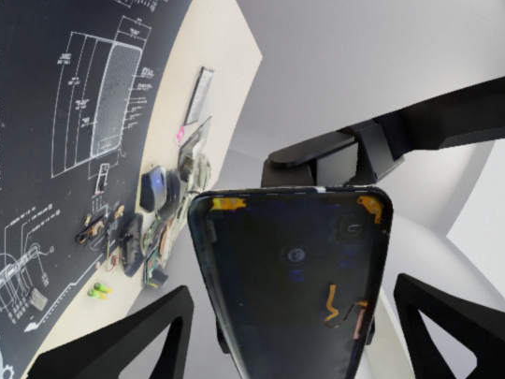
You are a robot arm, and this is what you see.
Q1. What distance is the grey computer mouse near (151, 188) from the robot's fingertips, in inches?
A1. 10.2 in

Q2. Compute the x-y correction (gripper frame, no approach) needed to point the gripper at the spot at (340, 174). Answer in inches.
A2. Right 3.2 in and down 0.9 in

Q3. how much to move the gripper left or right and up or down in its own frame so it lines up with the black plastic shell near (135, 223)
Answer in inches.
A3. Left 8.0 in and down 2.3 in

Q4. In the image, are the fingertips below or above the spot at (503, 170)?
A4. Below

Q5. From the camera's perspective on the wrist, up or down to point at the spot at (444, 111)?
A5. Up

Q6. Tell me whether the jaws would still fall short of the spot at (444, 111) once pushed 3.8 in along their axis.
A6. Yep

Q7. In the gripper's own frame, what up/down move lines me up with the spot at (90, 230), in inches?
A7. Down 0.6 in

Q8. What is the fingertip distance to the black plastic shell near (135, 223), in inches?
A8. 10.8 in

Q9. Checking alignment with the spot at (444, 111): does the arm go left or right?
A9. Right

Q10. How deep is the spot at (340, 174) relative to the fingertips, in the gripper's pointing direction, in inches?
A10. 10.4 in

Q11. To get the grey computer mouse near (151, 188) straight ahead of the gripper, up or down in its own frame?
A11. Down

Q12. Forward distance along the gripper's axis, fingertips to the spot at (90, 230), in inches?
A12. 2.9 in

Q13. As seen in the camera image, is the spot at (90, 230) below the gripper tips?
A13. Nope

